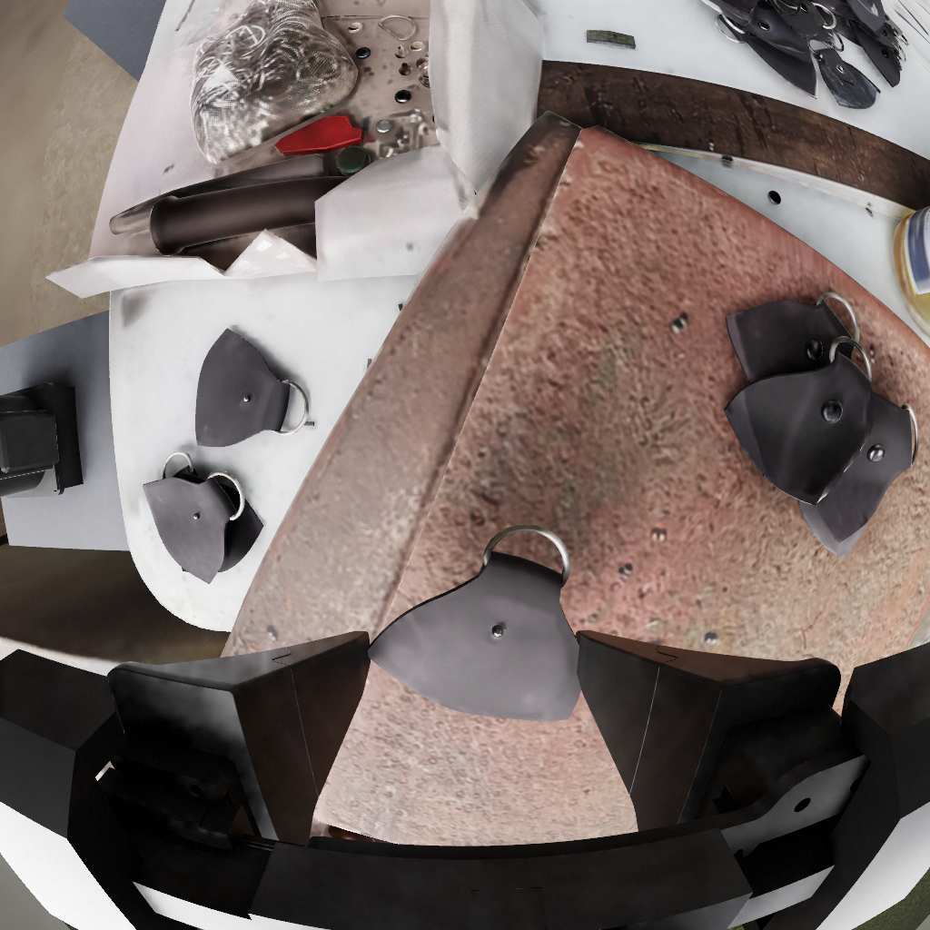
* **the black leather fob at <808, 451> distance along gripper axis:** 1.5 cm
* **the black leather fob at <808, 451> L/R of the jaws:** right
